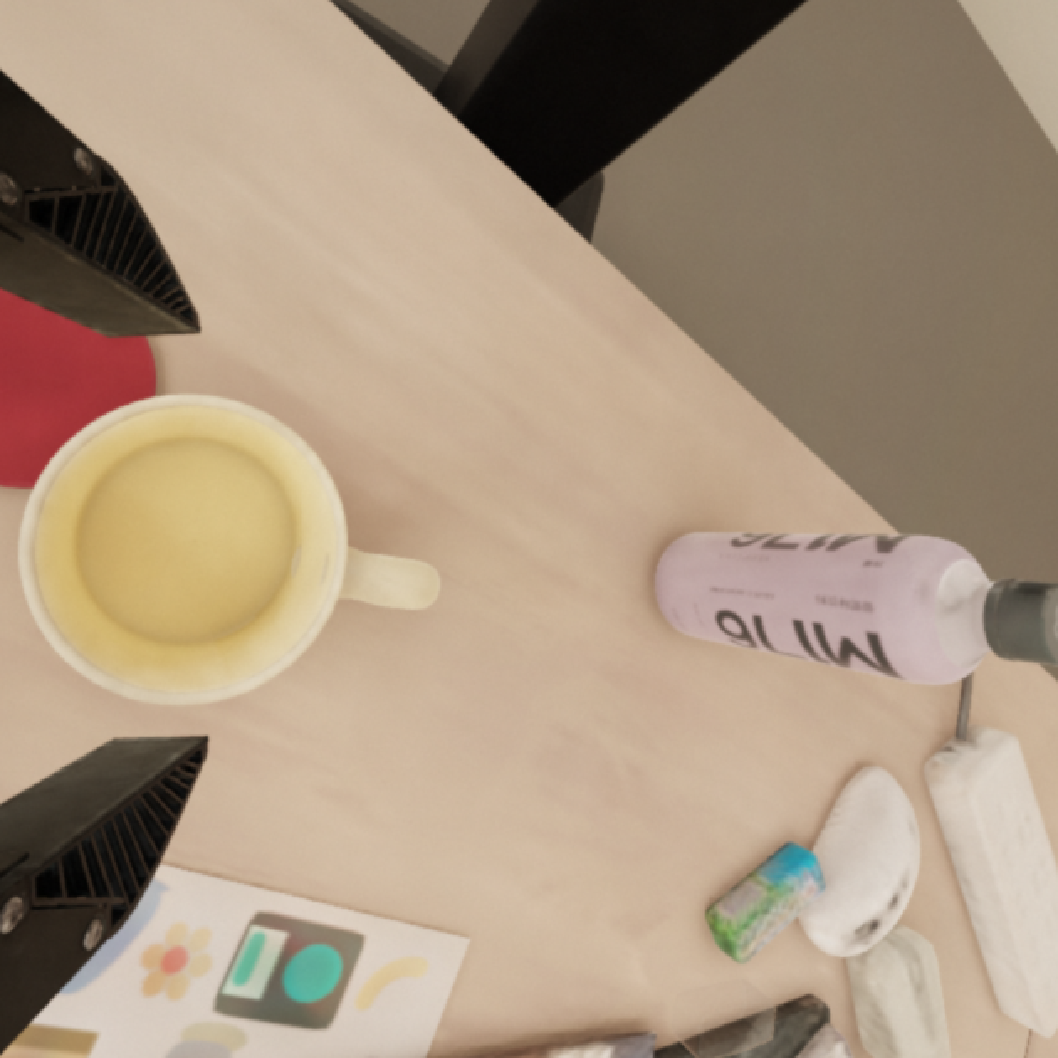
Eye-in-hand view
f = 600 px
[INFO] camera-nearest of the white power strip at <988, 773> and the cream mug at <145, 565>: The cream mug
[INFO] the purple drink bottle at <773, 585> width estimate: 6.0 centimetres
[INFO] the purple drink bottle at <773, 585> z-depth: 28.5 centimetres
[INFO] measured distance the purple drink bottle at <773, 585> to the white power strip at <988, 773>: 34.2 centimetres
